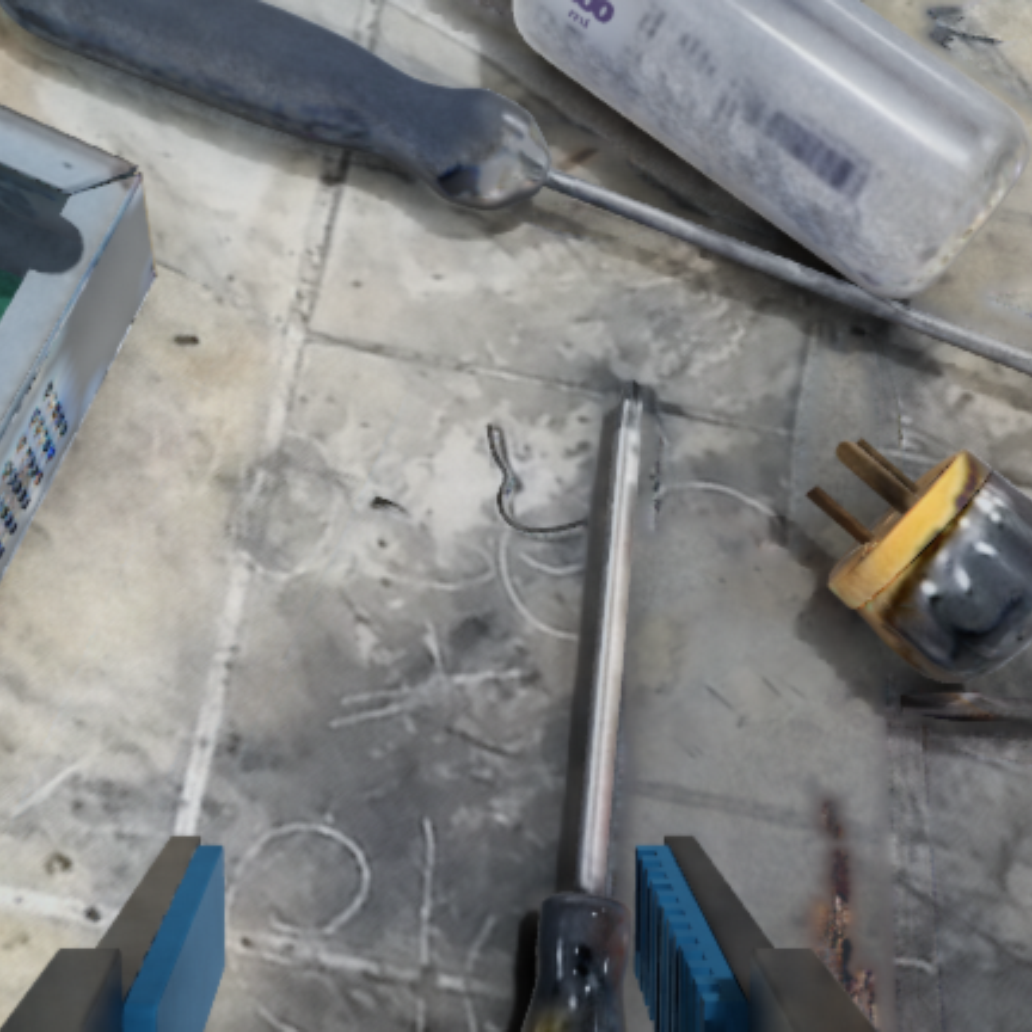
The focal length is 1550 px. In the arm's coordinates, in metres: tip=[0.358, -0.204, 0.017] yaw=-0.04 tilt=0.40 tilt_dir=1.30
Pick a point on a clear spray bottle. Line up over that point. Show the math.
Clear spray bottle: at (701, 84)
Spot straight below the gripper: (379, 924)
Offset right in the image ≈ 0.057 m
Offset up in the image ≈ 0.153 m
Image right, in the arm's axes = (cos(yaw), sin(yaw)) = (cos(-0.04), sin(-0.04)) = (0.999, -0.040)
Image up, in the arm's axes = (-sin(yaw), cos(yaw)) = (0.040, 0.999)
Move = offset right × image right + offset up × image up = 0.057 × (0.999, -0.040) + 0.153 × (0.040, 0.999) = (0.063, 0.151) m
New position = tip + move = (0.358, -0.204) + (0.063, 0.151) = (0.421, -0.053) m
Length of the move = √(0.063² + 0.151²) = 0.164 m
Already lined up (within 0.02 m)? 0.164 ≥ 0.02, so no
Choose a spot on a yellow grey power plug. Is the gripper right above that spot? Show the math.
Yellow grey power plug: at (987, 591)
Spot straight below the gripper: (379, 924)
Offset right in the image ≈ 0.102 m
Offset up in the image ≈ 0.056 m
Image right, in the arm's axes = (cos(yaw), sin(yaw)) = (cos(-0.04), sin(-0.04)) = (0.999, -0.040)
Image up, in the arm's axes = (-sin(yaw), cos(yaw)) = (0.040, 0.999)
Move = offset right × image right + offset up × image up = 0.102 × (0.999, -0.040) + 0.056 × (0.040, 0.999) = (0.104, 0.052) m
New position = tip + move = (0.358, -0.204) + (0.104, 0.052) = (0.462, -0.152) m
Length of the move = √(0.104² + 0.052²) = 0.116 m
Lined up (within 0.02 m)? 0.116 ≥ 0.02, so no
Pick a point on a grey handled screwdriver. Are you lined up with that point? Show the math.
Grey handled screwdriver: at (304, 72)
Spot straight below the gripper: (379, 924)
Offset right in the image ≈ -0.017 m
Offset up in the image ≈ 0.159 m
Image right, in the arm's axes = (cos(yaw), sin(yaw)) = (cos(-0.04), sin(-0.04)) = (0.999, -0.040)
Image up, in the arm's axes = (-sin(yaw), cos(yaw)) = (0.040, 0.999)
Move = offset right × image right + offset up × image up = -0.017 × (0.999, -0.040) + 0.159 × (0.040, 0.999) = (-0.011, 0.160) m
New position = tip + move = (0.358, -0.204) + (-0.011, 0.160) = (0.347, -0.044) m
Length of the move = √((-0.011)² + 0.160²) = 0.160 m
Lined up (within 0.02 m)? 0.160 ≥ 0.02, so no
